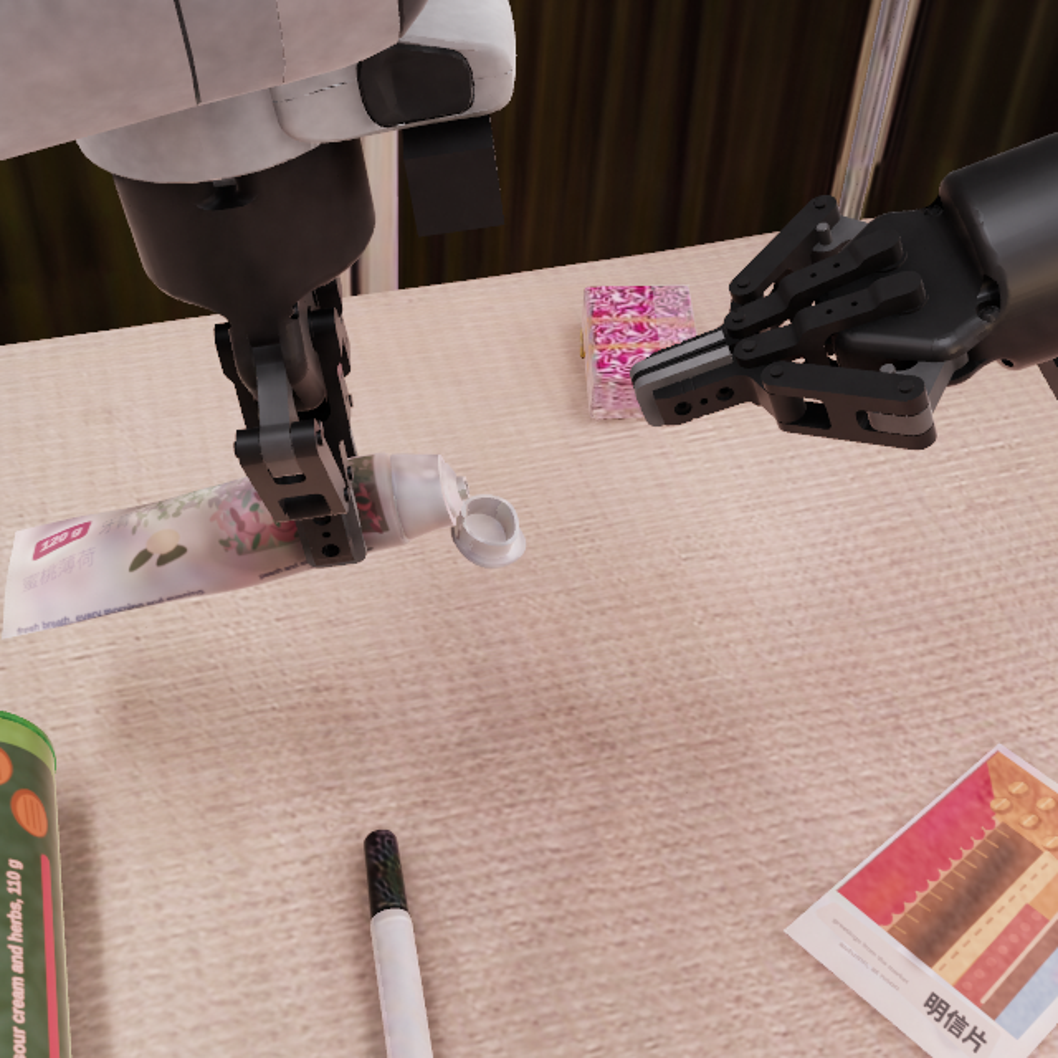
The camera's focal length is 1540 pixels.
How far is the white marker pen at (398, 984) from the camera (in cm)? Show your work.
Physical span ≈ 1.5 cm
Edge pixels: (378, 987), (421, 981)
Apparent span = √((421 - 378)² + (987 - 981)²) = 43 px
Depth = focal length · physical span / apparent span = 1540 · 1.5 / 43 = 53.7 cm
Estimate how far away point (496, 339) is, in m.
0.86
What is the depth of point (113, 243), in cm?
102.9
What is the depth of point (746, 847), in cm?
61.6
